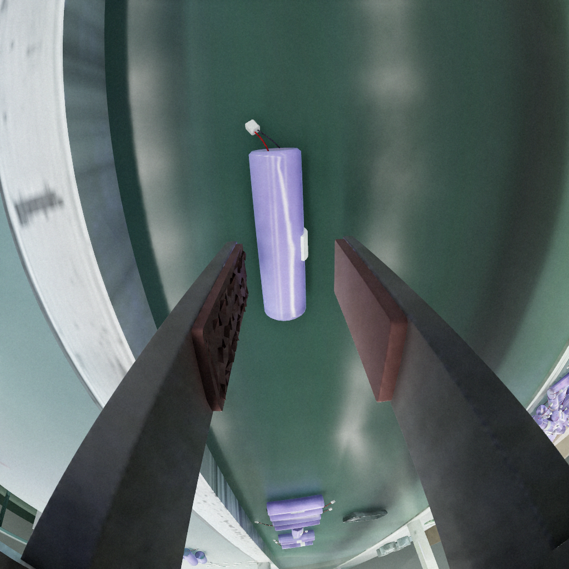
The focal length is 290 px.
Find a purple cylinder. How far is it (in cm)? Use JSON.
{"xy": [284, 188], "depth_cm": 9.1}
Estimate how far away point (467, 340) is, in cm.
17.7
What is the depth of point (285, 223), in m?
0.10
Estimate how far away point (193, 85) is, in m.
0.09
